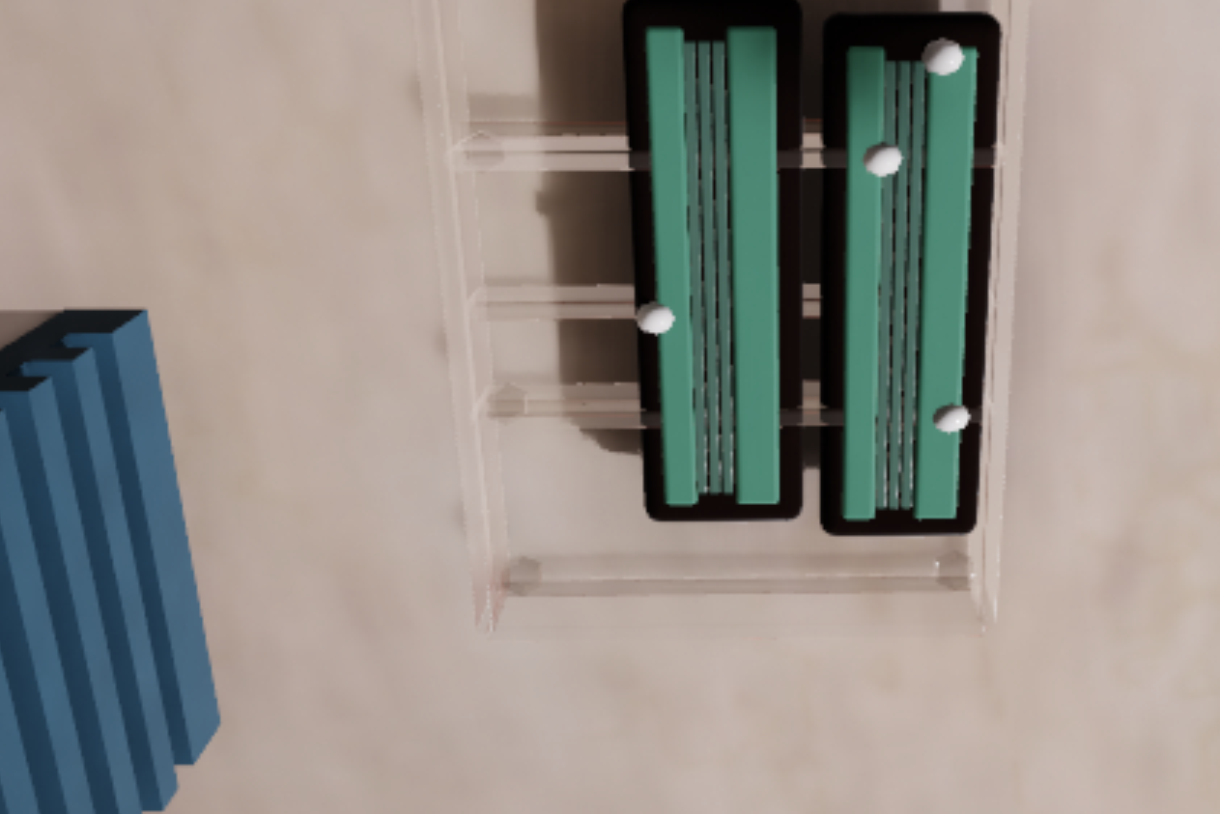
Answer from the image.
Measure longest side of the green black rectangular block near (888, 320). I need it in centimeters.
4.0 cm
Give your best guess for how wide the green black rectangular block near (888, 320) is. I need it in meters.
0.013 m
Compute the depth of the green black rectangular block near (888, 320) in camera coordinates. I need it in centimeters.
10.7 cm
